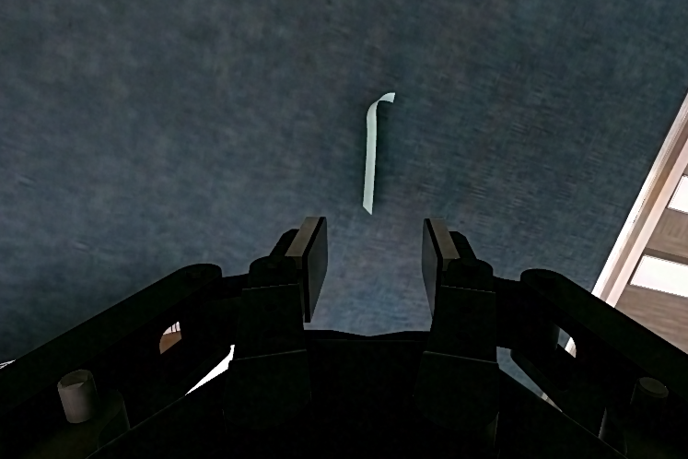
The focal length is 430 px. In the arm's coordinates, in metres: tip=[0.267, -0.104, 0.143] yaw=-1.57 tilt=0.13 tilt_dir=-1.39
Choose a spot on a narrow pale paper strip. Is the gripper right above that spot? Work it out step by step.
Narrow pale paper strip: at (367, 203)
Spot straight below the gripper: (354, 175)
Gap right in the image ≈ 0.007 m
Gap up in the image ≈ -0.016 m
Image right, in the arm's axes = (cos(yaw), sin(yaw)) = (cos(-1.57), sin(-1.57)) = (0.001, -1.000)
Image up, in the arm's axes = (-sin(yaw), cos(yaw)) = (1.000, 0.001)
Move = gap right × image right + gap up × image up = 0.007 × (0.001, -1.000) + (-0.016) × (1.000, 0.001) = (-0.016, -0.007) m
New position = tip + move = (0.267, -0.104) + (-0.016, -0.007) = (0.251, -0.111) m
Length of the move = √((-0.016)² + (-0.007)²) = 0.017 m
Lined up (within 0.02 m)? 0.017 < 0.02, so yes
